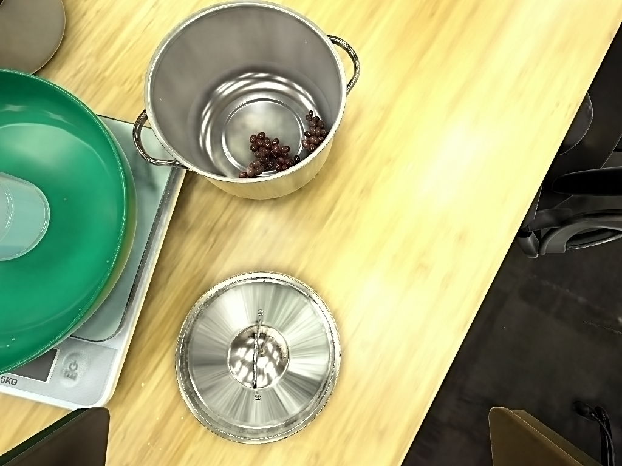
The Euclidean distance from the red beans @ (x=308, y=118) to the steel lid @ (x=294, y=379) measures eight inches.
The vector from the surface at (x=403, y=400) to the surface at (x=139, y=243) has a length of nine inches.
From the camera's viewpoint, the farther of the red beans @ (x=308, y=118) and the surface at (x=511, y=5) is the surface at (x=511, y=5).
